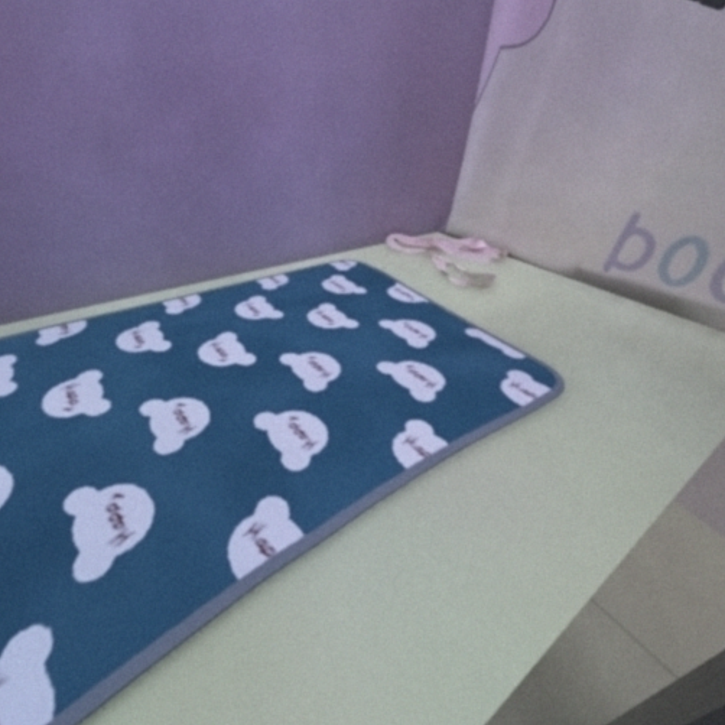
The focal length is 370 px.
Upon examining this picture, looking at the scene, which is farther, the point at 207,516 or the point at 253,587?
the point at 207,516

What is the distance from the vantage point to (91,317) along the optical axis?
1.465 feet

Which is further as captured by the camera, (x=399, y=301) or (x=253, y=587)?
(x=399, y=301)

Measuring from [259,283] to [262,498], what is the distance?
38.3cm

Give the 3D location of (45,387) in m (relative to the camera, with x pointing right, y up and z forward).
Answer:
(-0.329, -0.022, 0.339)

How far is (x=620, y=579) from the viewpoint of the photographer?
108.5 centimetres

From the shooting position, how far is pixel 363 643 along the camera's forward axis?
0.23 metres

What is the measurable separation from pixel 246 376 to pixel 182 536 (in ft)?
0.57

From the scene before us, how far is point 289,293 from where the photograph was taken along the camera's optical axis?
1.806ft

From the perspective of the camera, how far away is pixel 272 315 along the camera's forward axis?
1.622 ft

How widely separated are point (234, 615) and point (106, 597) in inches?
3.09

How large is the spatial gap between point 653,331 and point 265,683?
610 mm

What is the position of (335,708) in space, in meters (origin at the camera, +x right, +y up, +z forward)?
(-0.019, -0.172, 0.204)

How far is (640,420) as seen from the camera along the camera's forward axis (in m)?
0.41

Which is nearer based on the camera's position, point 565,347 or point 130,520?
point 130,520

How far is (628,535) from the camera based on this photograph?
0.31 m

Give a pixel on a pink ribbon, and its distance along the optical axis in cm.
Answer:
(432,241), 77.6 cm

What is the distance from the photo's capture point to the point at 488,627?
0.25 m
